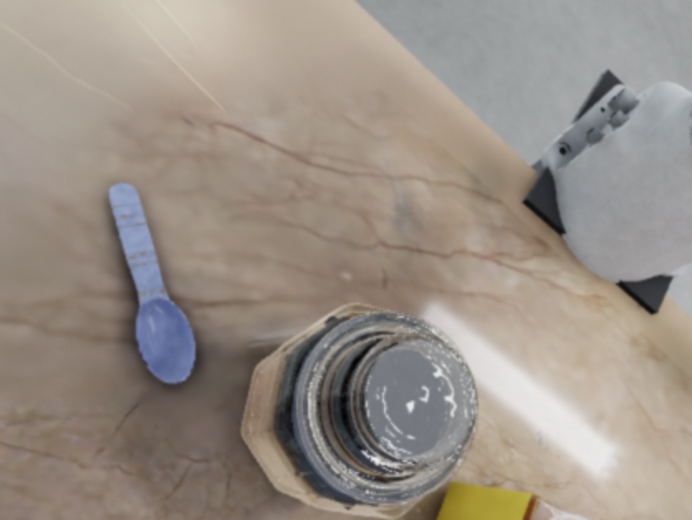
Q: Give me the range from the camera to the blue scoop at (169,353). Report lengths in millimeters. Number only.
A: 387
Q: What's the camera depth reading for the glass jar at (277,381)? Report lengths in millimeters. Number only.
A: 294
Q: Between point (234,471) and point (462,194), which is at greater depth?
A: point (462,194)
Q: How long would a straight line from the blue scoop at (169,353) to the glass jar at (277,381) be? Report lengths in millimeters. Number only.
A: 125
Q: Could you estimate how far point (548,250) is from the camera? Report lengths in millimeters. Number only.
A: 513
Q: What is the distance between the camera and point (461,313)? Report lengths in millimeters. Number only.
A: 466
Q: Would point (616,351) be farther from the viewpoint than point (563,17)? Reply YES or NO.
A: NO
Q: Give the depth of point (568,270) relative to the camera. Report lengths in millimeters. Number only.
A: 513
